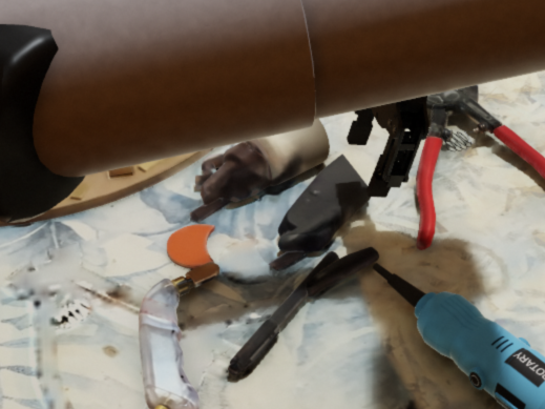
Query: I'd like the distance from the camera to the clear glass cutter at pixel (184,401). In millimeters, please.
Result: 993 millimeters
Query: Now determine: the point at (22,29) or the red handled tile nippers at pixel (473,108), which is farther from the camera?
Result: the red handled tile nippers at pixel (473,108)
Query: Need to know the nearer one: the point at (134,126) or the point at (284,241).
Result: the point at (134,126)
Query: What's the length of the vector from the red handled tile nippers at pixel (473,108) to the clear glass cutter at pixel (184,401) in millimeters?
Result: 402 millimeters
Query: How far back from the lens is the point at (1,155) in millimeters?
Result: 548 millimeters
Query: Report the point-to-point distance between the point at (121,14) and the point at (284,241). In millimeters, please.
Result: 574 millimeters
